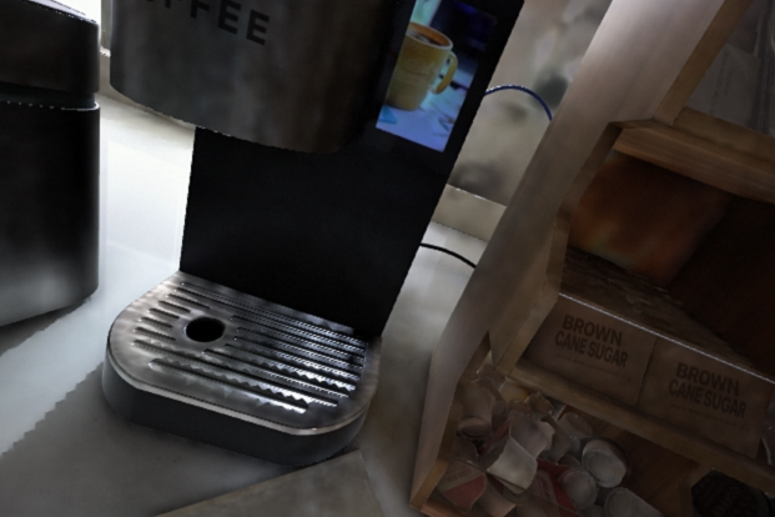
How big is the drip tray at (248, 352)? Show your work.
Actual span ~ 19.6 cm
Edges: (117, 316), (371, 399)
Span in the image = sqrt((371 - 117)**2 + (399 - 316)**2) = 267 px
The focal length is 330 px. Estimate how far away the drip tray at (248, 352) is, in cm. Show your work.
Depth = focal length * actual span / span in the image = 330 * 19.6 / 267 = 24.2 cm
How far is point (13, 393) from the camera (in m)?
0.211
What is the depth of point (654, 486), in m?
0.241
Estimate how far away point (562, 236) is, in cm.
17.7
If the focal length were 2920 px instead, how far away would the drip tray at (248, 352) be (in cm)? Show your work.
Depth = focal length * actual span / span in the image = 2920 * 19.6 / 267 = 214.4 cm
